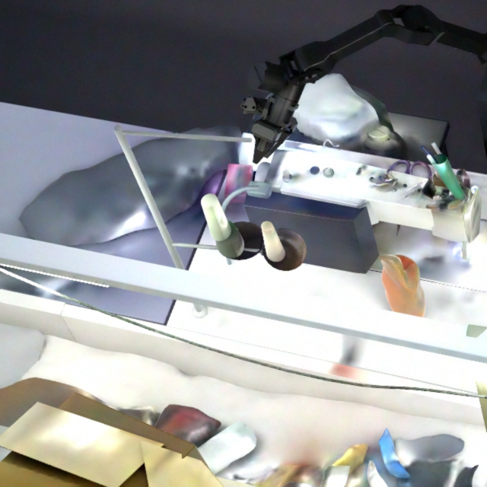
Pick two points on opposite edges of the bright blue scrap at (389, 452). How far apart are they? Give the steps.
Actual size: about 10.4 cm
Endpoints: (381, 436), (401, 478)
Apparent size = sqrt((401 - 381)^2 + (478 - 436)^2) = 47 px
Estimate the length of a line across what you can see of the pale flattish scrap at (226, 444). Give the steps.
Actual size: about 7.3 cm
Endpoints: (219, 433), (237, 459)
Apparent size = sqrt((237 - 219)^2 + (459 - 433)^2) = 32 px
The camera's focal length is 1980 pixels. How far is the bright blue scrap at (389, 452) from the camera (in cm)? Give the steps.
Distance from the camera = focal length * actual size / apparent size = 1980 * 10.4 / 47 = 438.1 cm
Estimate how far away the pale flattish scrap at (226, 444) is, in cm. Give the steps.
Distance from the camera = focal length * actual size / apparent size = 1980 * 7.3 / 32 = 451.7 cm
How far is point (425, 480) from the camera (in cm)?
417.7
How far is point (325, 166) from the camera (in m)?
4.268
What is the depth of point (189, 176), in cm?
454.8
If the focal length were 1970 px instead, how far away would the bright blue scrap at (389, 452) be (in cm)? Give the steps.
Distance from the camera = focal length * actual size / apparent size = 1970 * 10.4 / 47 = 435.9 cm
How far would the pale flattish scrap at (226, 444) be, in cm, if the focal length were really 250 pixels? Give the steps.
Distance from the camera = focal length * actual size / apparent size = 250 * 7.3 / 32 = 57.0 cm
